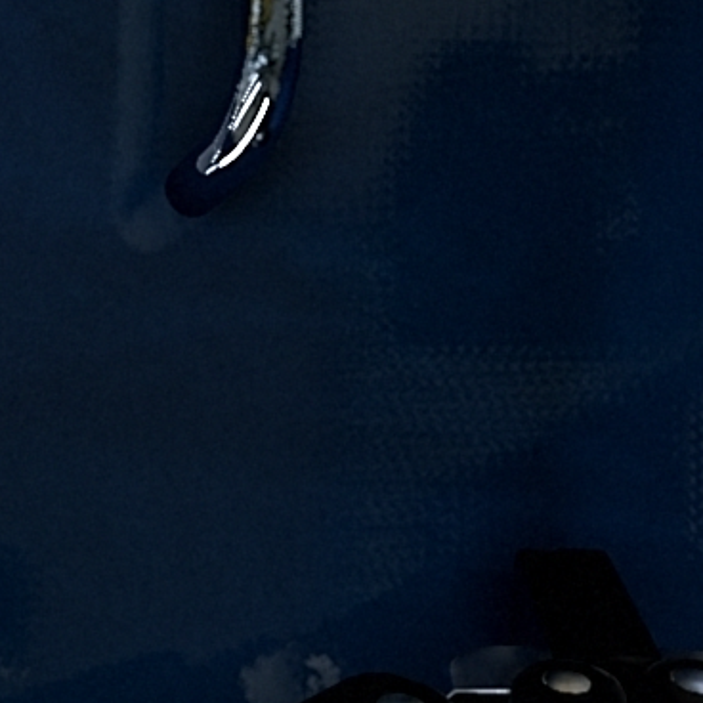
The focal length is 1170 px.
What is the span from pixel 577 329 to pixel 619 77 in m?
0.045

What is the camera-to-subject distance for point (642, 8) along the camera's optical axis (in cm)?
20.6

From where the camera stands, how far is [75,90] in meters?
0.154

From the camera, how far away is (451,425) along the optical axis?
172mm

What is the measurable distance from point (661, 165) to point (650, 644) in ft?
0.313

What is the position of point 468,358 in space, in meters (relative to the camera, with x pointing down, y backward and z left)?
(0.001, -0.175, -0.017)

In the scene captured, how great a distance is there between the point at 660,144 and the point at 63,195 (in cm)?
10.4

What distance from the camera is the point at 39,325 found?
14.6cm

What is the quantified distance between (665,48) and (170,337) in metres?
0.106

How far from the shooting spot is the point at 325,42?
0.174 meters

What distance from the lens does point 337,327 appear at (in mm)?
166

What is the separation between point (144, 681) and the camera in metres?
0.143

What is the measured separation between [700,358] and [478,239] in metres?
0.046

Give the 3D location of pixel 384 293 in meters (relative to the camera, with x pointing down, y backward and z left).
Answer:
(-0.008, -0.171, -0.005)

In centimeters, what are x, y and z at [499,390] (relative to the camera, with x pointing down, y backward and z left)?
(0.6, -17.7, -2.2)

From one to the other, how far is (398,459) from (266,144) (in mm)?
51

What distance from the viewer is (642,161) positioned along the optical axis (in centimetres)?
19.9

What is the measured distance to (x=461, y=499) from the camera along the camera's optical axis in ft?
0.558
